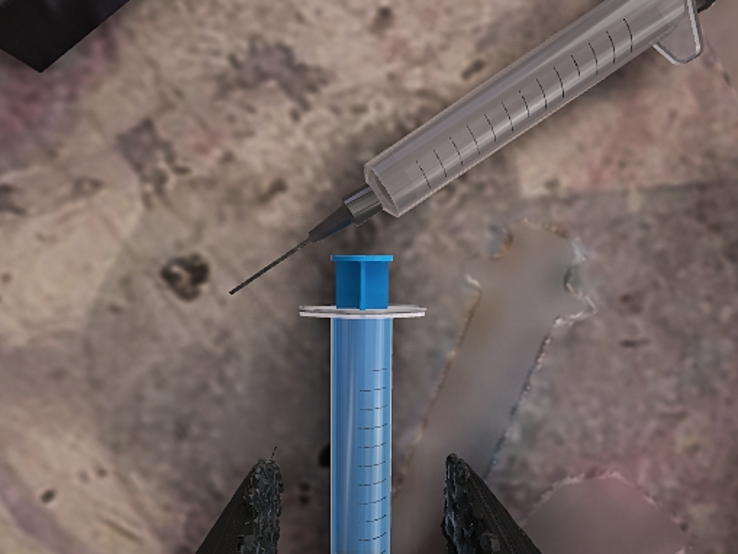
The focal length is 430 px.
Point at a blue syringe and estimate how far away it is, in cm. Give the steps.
Position in the image: (366, 354)
Endpoints: (330, 540), (369, 255)
Span in pixels = √((369 − 330)² + (540 − 255)²) = 288 px
Real span ≈ 7.2 cm
Distance from the camera = focal length × real span ÷ span in pixels = 430 × 7.2 ÷ 288 = 10.8 cm
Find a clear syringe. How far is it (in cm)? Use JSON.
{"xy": [637, 12], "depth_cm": 9.3}
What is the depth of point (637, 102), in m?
0.11
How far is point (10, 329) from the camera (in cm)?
11.2
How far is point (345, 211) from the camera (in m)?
0.10
